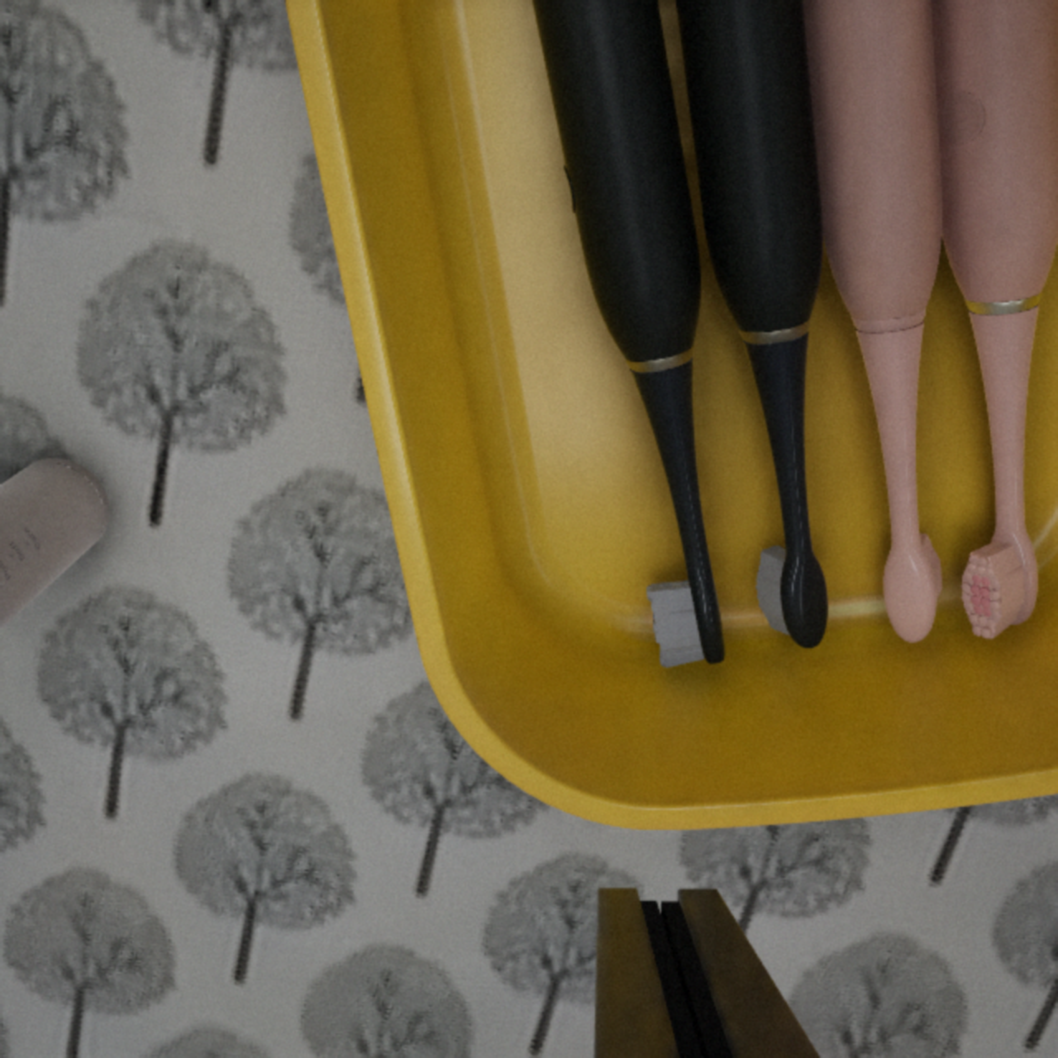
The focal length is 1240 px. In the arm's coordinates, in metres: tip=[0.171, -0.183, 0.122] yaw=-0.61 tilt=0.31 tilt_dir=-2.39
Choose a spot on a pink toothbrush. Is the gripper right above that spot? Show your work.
Pink toothbrush: at (880, 141)
Where the gripper would land: (636, 497)
Gap right in the image ≈ 0.044 m
Gap up in the image ≈ 0.082 m
Image right, in the arm's axes = (cos(yaw), sin(yaw)) = (cos(-0.61), sin(-0.61)) = (0.820, -0.573)
Image up, in the arm's axes = (-sin(yaw), cos(yaw)) = (0.573, 0.820)
Move = gap right · image right + gap up · image up = 0.044 · (0.820, -0.573) + 0.082 · (0.573, 0.820) = (0.083, 0.042) m
Target = tip + move = (0.171, -0.183) + (0.083, 0.042) = (0.254, -0.141) m
Length of the move = √(0.083² + 0.042²) = 0.093 m
Lined up (within 0.02 m)? 0.093 ≥ 0.02, so no
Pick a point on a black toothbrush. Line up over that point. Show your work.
Black toothbrush: at (757, 182)
Where the gripper would land: (636, 497)
Gap right in the image ≈ 0.021 m
Gap up in the image ≈ 0.075 m
Image right, in the arm's axes = (cos(yaw), sin(yaw)) = (cos(-0.61), sin(-0.61)) = (0.820, -0.573)
Image up, in the arm's axes = (-sin(yaw), cos(yaw)) = (0.573, 0.820)
Move = gap right · image right + gap up · image up = 0.021 · (0.820, -0.573) + 0.075 · (0.573, 0.820) = (0.060, 0.049) m
Target = tip + move = (0.171, -0.183) + (0.060, 0.049) = (0.231, -0.134) m
Length of the move = √(0.060² + 0.049²) = 0.077 m
Lined up already (within 0.02 m)? 0.077 ≥ 0.02, so no
